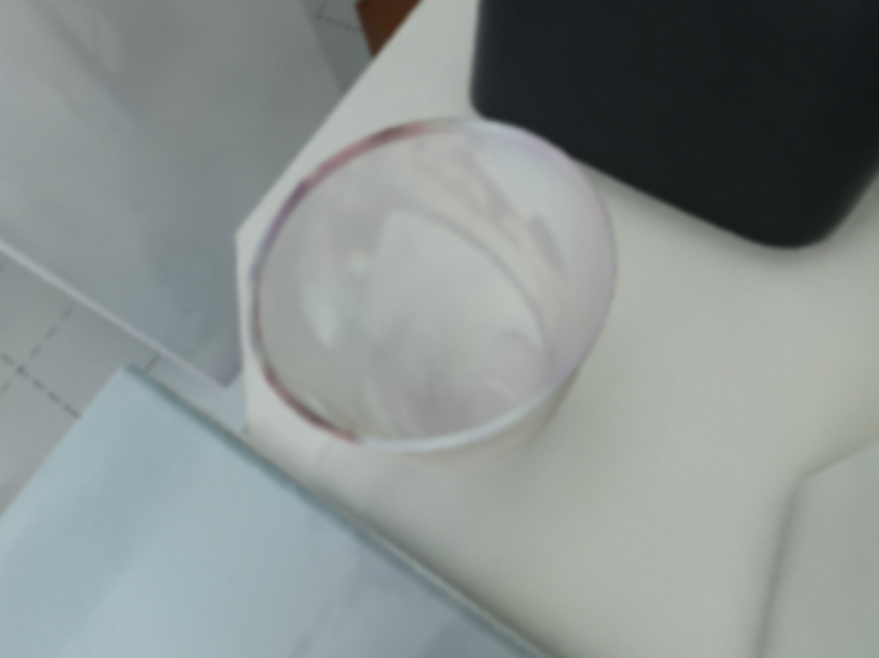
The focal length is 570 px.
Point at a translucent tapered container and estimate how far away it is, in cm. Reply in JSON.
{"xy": [394, 247], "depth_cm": 21.5}
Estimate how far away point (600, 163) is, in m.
0.307
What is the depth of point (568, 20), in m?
0.259
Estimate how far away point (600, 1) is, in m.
0.243
